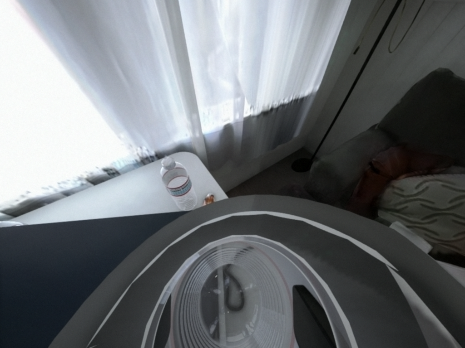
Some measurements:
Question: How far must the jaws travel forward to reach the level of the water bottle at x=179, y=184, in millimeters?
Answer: Close to 274 mm.

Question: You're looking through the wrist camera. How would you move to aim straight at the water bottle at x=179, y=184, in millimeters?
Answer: Move the gripper 124 mm to the left and 56 mm up.

